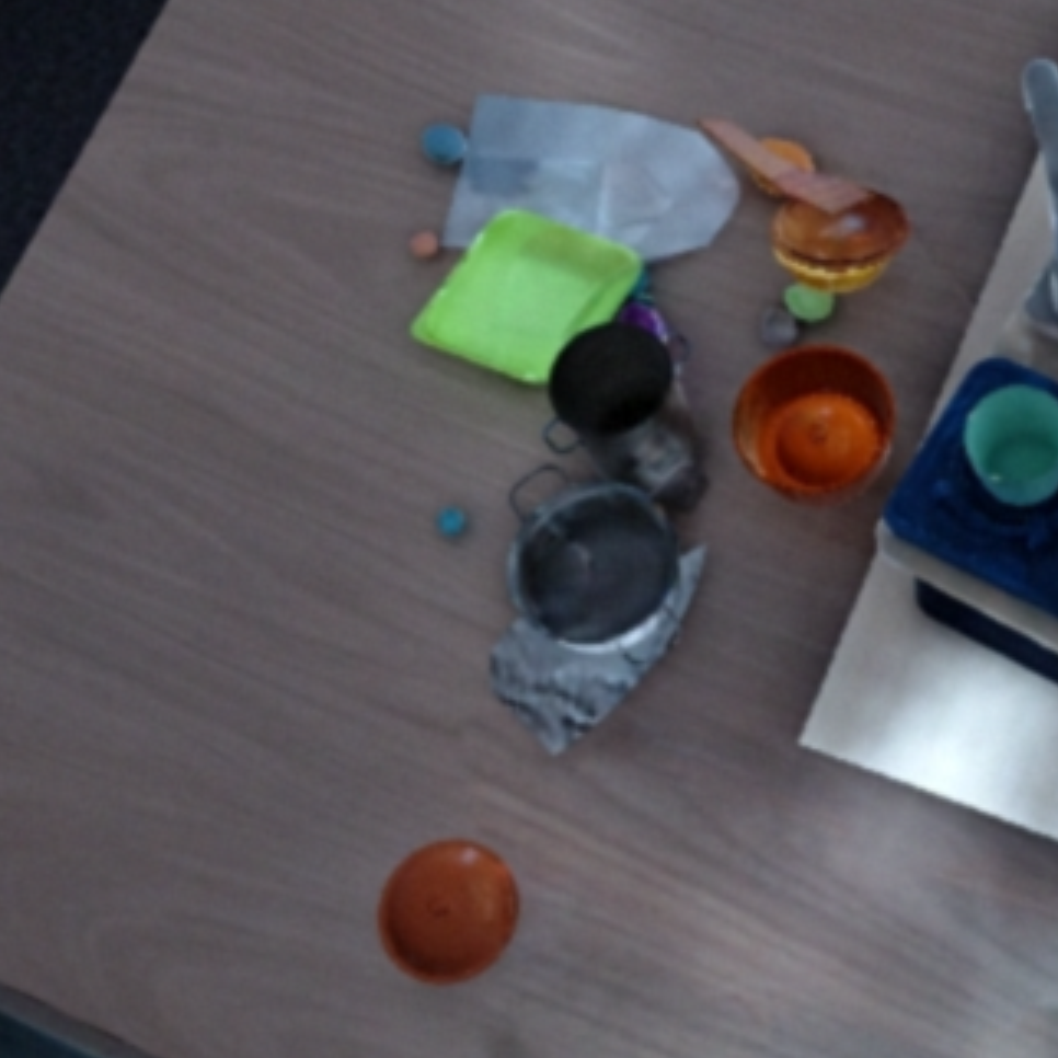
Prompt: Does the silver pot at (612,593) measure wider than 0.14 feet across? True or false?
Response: True

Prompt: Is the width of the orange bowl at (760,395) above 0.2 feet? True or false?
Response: True

